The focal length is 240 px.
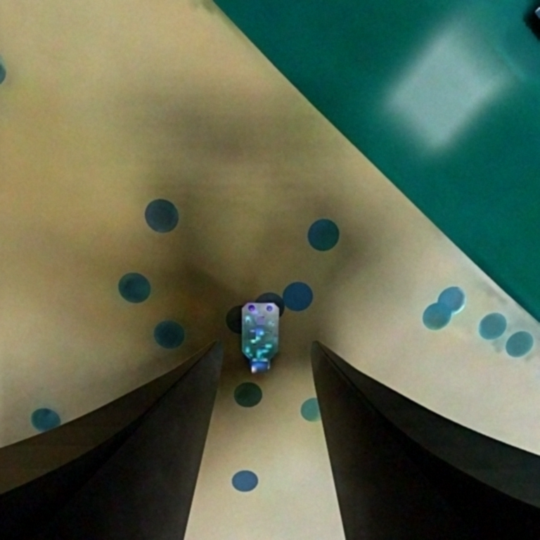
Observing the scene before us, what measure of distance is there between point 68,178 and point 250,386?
146 mm

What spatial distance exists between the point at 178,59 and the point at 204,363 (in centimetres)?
13.4

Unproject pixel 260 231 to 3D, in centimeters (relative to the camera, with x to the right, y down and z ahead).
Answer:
(-0.5, -2.0, 12.8)

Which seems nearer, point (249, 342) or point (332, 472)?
point (332, 472)

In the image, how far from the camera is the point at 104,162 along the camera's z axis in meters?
0.119

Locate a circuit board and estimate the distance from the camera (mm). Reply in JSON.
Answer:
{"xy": [267, 331], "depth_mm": 137}

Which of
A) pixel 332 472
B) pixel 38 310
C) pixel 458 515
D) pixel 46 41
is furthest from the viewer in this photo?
pixel 38 310

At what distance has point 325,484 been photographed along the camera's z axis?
160 millimetres

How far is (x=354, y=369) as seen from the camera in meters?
0.074

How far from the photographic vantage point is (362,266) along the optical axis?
0.133m

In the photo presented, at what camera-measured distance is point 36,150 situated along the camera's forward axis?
4.58 inches

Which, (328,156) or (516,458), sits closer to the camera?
(516,458)

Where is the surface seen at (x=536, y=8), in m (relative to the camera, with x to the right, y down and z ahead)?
(0.136, -0.134, 0.123)

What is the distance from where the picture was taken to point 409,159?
135mm

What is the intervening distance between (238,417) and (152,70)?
7.45 inches

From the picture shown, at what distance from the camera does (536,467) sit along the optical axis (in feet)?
0.100

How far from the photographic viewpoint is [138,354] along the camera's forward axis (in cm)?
13.8

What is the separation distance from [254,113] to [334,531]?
267 mm
